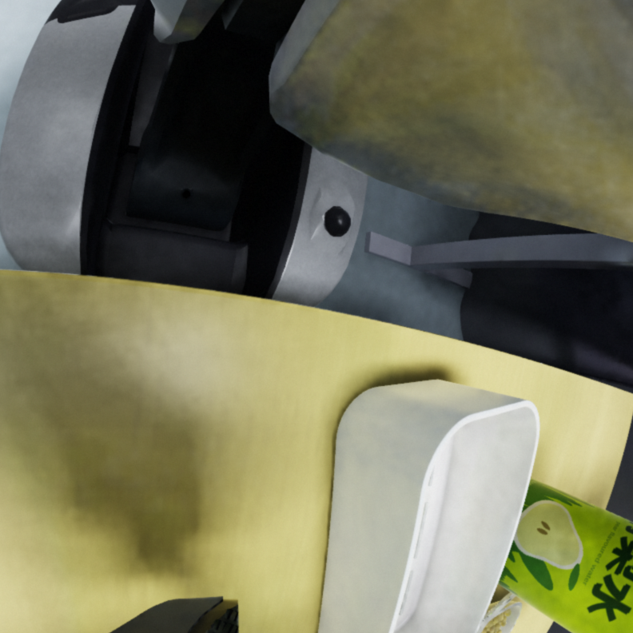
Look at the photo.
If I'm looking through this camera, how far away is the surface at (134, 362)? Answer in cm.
10.2

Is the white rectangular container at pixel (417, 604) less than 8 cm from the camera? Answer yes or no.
No.

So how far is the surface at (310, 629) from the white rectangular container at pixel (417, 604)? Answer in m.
0.071

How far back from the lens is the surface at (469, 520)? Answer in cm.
15.5

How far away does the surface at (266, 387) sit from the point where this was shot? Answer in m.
0.124

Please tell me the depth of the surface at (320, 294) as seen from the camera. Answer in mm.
631

